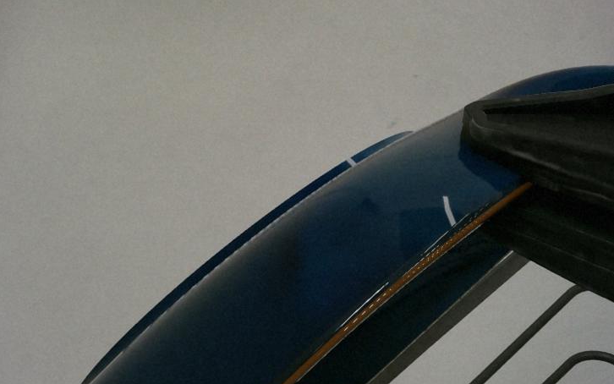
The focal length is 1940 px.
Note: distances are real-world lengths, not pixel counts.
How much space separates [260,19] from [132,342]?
67.0cm

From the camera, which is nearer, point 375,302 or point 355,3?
point 375,302

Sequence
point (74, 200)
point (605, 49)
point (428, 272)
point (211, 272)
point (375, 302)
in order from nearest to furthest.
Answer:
point (375, 302) < point (211, 272) < point (428, 272) < point (74, 200) < point (605, 49)

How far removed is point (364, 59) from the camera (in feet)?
3.374

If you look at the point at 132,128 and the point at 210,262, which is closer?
the point at 210,262

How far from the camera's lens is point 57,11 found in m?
1.048

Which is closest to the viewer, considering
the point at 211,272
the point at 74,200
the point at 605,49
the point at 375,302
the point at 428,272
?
the point at 375,302

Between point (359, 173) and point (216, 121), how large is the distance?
1.942ft

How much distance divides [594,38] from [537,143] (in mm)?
690

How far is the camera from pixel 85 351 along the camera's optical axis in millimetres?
835

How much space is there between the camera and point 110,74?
39.52 inches

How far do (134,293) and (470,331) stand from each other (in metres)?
0.151

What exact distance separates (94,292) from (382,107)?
0.673ft

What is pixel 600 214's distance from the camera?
15.39 inches

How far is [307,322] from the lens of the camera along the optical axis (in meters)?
0.358

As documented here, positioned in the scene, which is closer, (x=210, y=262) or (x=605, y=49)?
(x=210, y=262)

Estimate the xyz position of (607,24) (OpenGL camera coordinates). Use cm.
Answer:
(16.6, 9.3, -107.1)

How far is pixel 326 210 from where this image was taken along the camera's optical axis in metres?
0.377

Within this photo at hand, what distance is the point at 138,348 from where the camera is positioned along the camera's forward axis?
0.388 m

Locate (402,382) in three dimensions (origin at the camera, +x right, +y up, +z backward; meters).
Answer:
(0.041, -0.082, -0.831)

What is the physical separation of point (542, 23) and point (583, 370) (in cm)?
28.2

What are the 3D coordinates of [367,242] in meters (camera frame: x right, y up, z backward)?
(0.011, -0.009, -0.364)

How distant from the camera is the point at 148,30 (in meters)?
1.038
